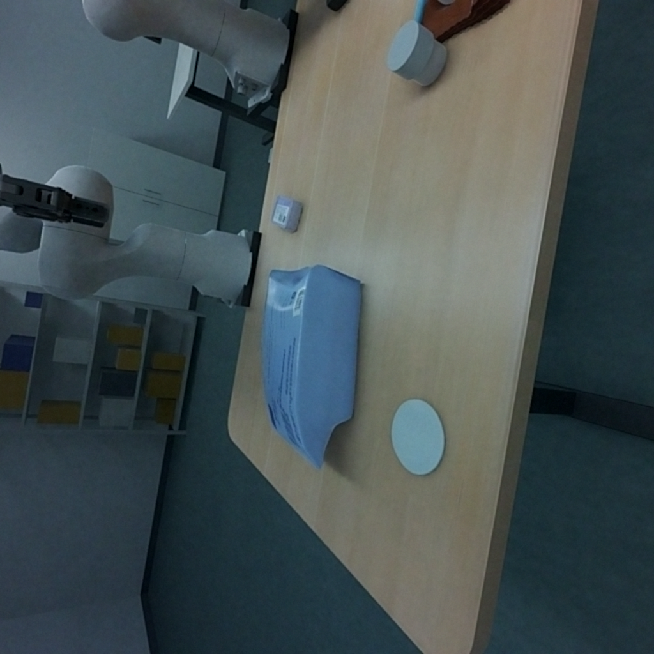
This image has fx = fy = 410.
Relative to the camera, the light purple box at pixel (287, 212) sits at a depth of 30 inches.
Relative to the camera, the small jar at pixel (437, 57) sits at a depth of 19 inches.
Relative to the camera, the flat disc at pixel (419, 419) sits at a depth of 17 inches.
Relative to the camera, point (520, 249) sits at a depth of 14 inches.
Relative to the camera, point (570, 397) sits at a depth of 38 inches.
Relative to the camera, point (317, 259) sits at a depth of 27 inches.
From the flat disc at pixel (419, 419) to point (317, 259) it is 14 inches.
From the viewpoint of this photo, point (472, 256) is 16 inches away.
